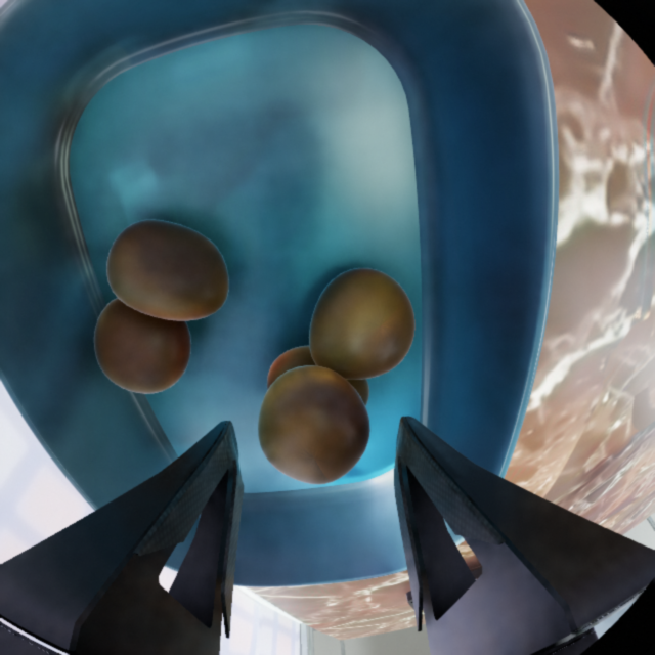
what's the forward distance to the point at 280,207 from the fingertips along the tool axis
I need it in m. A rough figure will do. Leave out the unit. 0.04
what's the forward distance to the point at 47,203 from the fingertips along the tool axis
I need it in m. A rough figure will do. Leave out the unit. 0.03
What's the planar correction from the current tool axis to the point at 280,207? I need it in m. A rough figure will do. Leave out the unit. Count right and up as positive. -0.01, 0.06
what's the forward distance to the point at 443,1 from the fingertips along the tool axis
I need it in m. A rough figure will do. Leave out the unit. 0.01
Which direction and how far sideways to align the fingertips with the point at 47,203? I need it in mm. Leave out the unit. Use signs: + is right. -99
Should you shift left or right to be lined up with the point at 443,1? right
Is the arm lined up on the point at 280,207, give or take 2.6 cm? no
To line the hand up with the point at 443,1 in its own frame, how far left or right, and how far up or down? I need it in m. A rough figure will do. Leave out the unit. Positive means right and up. 0.03, 0.12
